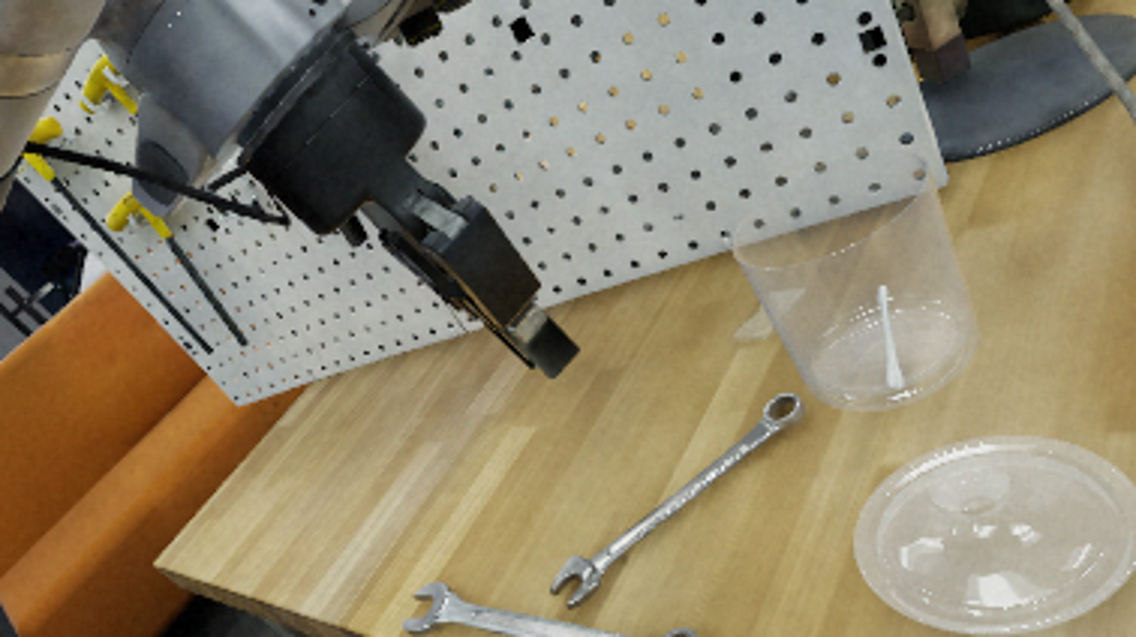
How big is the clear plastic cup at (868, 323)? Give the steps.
True size: about 12.4 cm
Opposite edges: (817, 168), (897, 408)
Size in the image = sqrt((897 - 817)^2 + (408 - 168)^2) = 253 px
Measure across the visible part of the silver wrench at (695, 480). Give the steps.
True size: about 15.0 cm
Opposite edges: (579, 579), (796, 396)
Size in the image = sqrt((796 - 579)^2 + (579 - 396)^2) = 284 px
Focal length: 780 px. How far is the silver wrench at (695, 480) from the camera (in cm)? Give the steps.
Distance from the camera = focal length * true size / size in the image = 780 * 15.0 / 284 = 41.2 cm
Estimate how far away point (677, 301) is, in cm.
56.7
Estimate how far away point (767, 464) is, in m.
0.399
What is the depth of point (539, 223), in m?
0.626
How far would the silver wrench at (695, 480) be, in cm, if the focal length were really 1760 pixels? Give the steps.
Distance from the camera = focal length * true size / size in the image = 1760 * 15.0 / 284 = 93.0 cm
